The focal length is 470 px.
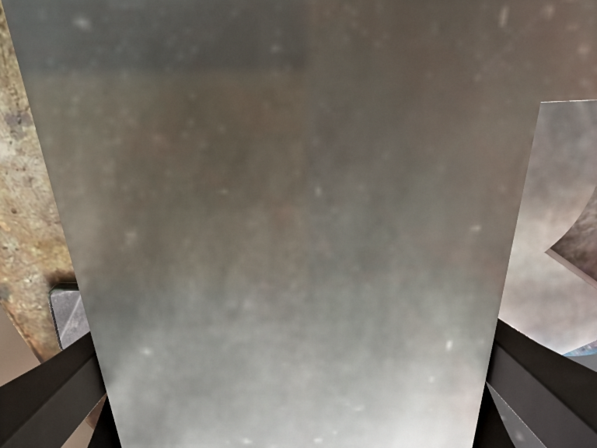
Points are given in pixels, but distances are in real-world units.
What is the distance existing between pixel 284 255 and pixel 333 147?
0.062ft

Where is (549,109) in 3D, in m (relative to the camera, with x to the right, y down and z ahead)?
(0.175, -0.080, 0.330)

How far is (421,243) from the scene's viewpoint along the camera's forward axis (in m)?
0.074

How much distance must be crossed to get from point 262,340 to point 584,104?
33.7cm

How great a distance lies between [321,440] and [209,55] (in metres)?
0.074

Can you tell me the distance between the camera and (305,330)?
8.1 centimetres

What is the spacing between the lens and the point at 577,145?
342 mm

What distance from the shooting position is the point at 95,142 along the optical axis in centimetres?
6.6

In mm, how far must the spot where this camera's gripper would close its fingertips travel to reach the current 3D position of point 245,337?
39

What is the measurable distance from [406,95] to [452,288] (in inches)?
1.30

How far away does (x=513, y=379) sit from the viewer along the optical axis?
79 millimetres

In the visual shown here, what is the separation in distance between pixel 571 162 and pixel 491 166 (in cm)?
33.0

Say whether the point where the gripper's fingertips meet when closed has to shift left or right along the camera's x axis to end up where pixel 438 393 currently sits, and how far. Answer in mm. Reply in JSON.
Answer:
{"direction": "right", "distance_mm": 27}

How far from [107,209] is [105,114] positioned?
0.56 inches

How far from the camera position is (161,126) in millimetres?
65

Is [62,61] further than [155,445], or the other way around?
[155,445]

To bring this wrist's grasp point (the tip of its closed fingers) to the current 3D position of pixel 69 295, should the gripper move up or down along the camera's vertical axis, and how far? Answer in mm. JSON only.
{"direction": "down", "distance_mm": 43}

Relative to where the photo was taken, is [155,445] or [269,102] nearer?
[269,102]

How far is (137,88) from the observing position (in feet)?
0.205

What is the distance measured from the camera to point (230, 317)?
7.9cm

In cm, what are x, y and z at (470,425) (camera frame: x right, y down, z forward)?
(3.3, 3.9, 9.2)

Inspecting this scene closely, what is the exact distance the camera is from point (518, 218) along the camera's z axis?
1.199 feet

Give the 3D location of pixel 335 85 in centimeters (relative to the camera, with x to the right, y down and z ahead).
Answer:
(0.5, -1.8, 6.3)

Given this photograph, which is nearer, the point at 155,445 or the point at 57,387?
the point at 57,387

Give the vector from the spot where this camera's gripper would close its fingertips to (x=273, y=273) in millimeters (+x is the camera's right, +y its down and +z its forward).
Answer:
(-3, -14, -44)
